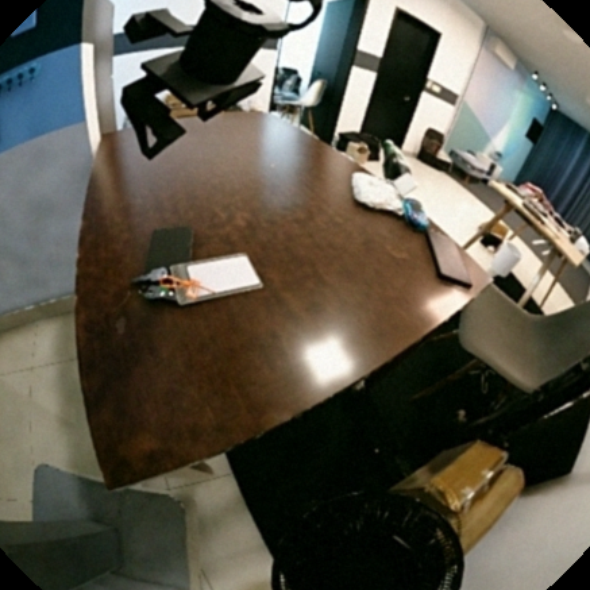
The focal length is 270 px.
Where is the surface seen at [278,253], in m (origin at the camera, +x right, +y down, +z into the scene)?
(-0.024, -0.061, 0.387)

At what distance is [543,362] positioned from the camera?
68.8cm

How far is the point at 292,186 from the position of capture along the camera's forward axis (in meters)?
0.53

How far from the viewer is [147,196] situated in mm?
437

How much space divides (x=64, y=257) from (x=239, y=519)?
3.945 ft

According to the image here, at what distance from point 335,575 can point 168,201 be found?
0.68 metres

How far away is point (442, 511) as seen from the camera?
0.52 metres

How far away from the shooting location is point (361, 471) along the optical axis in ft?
2.69

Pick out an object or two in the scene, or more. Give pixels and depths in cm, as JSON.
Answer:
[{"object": "taped carton", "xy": [500, 484], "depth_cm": 50.6}, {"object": "dark card holder", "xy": [165, 245], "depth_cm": 35.1}, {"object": "clear plastic badge holder", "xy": [246, 277], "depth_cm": 34.2}, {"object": "black mesh-topped cylinder", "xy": [373, 563], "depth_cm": 22.4}, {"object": "smartphone", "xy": [443, 266], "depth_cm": 42.6}]

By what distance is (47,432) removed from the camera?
634mm

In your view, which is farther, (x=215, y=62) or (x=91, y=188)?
(x=91, y=188)

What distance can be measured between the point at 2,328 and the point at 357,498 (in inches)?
68.89

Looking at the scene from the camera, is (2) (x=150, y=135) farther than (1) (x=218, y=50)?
Yes

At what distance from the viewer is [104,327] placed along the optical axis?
25.8 centimetres

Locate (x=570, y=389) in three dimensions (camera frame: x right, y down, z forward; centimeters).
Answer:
(77.6, 26.4, 42.4)

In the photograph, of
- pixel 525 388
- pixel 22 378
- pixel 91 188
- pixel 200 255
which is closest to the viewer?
pixel 200 255

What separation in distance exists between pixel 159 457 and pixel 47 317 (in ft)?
4.47

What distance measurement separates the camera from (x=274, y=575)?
255 mm
